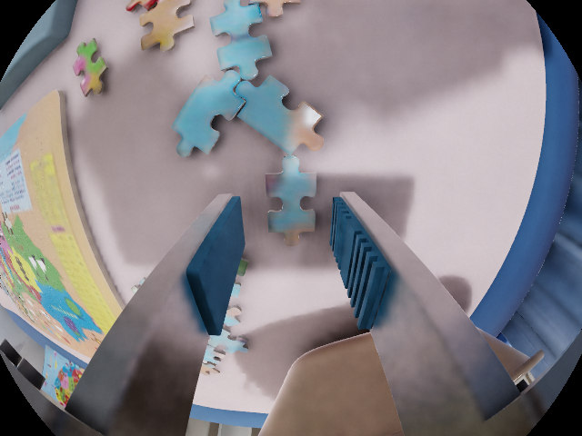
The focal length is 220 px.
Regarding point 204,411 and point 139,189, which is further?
point 204,411

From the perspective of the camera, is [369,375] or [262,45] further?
[369,375]

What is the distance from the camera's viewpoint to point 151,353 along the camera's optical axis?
23 mm

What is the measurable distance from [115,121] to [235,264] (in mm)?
93

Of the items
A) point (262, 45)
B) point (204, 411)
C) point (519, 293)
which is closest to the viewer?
point (262, 45)

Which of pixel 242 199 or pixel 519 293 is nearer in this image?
pixel 242 199

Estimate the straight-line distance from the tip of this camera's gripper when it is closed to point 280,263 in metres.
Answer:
0.034

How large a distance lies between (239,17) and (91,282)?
18.8 cm

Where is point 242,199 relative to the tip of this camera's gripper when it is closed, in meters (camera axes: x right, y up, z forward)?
(-0.020, 0.009, 0.010)

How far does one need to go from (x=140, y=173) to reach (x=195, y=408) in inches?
14.13

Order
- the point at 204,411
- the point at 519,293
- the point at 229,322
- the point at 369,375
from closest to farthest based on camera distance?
the point at 369,375, the point at 229,322, the point at 519,293, the point at 204,411

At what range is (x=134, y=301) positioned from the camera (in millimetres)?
29

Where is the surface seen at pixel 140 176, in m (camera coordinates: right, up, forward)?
(-0.074, 0.020, 0.090)

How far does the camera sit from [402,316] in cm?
3.4

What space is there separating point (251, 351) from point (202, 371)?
66 millimetres

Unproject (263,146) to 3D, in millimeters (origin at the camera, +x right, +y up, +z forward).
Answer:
(-11, 29, 87)

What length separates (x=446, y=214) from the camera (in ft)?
0.335

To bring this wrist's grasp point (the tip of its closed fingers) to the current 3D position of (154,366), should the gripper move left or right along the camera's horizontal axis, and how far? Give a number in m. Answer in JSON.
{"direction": "left", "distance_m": 0.019}

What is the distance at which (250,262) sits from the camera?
0.110m

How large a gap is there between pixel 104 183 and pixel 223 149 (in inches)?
2.94

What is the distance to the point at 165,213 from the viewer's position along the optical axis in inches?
3.87

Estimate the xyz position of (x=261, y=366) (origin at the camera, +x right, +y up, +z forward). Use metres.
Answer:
(-0.025, -0.125, 0.156)

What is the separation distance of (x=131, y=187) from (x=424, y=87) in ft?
0.491

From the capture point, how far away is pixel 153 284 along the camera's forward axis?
33mm

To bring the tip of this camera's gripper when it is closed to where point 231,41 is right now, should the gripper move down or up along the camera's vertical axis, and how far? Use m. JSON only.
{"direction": "up", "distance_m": 0.070}

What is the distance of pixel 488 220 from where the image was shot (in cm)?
10.5

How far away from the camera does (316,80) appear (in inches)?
3.01
